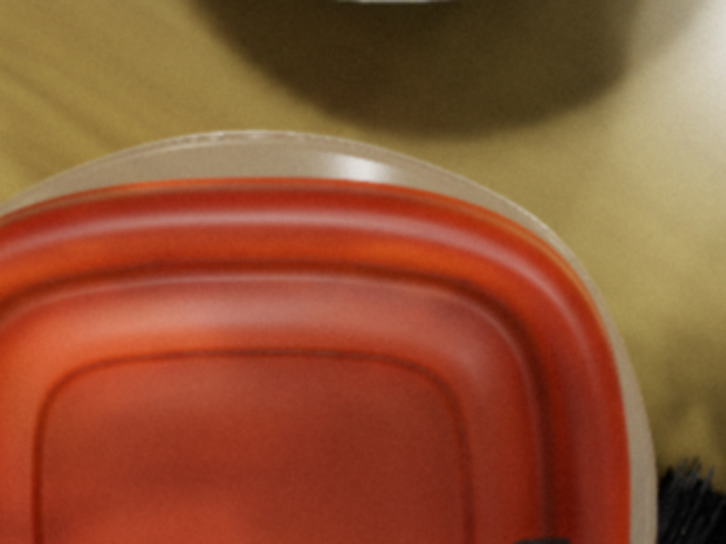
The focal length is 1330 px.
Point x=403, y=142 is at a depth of 268mm.
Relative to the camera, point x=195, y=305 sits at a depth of 192mm.
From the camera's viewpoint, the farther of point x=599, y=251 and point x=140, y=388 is point x=599, y=251.
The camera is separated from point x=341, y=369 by 195mm.
